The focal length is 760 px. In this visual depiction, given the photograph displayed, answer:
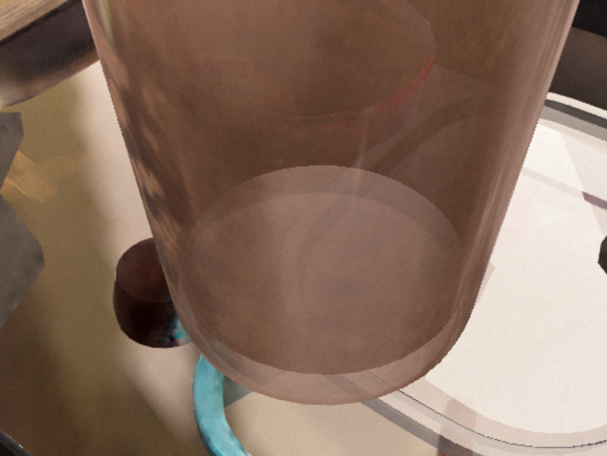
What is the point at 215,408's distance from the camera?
0.239 metres

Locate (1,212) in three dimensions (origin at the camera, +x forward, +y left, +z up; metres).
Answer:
(0.098, 0.039, 0.002)

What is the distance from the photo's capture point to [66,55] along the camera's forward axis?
1.102 feet

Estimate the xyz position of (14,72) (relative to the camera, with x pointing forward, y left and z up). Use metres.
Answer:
(0.329, 0.126, 0.067)

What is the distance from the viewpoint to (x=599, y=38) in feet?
1.147

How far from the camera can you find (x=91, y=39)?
1.104 ft

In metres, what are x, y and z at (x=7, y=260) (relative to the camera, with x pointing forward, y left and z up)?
(0.094, 0.037, -0.004)

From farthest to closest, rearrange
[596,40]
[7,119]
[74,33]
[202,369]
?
[596,40]
[74,33]
[202,369]
[7,119]

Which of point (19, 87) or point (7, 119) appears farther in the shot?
point (19, 87)

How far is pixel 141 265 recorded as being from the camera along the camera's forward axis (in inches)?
10.07

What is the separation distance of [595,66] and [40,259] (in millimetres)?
318

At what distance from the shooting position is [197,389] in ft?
0.800

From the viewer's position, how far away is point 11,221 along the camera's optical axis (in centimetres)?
9.9

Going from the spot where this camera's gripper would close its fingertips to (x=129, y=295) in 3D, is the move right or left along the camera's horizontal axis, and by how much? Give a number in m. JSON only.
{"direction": "left", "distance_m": 0.061}

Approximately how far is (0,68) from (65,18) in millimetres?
37

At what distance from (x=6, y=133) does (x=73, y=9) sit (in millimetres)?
243

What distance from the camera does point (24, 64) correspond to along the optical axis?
327 millimetres

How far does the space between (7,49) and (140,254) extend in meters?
0.119

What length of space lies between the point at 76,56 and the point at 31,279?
0.870ft

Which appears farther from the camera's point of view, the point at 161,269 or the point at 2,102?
the point at 2,102

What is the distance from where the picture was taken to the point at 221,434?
9.14 inches

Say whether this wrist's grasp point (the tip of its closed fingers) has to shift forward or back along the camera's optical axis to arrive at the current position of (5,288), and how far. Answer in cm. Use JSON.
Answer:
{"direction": "back", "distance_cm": 2.0}

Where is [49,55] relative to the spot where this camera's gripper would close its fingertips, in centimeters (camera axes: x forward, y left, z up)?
(21.8, 11.2, 6.5)

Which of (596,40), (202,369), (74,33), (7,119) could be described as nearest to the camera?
(7,119)

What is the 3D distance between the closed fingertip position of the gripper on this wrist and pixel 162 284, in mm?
153

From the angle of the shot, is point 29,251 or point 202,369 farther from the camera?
point 202,369
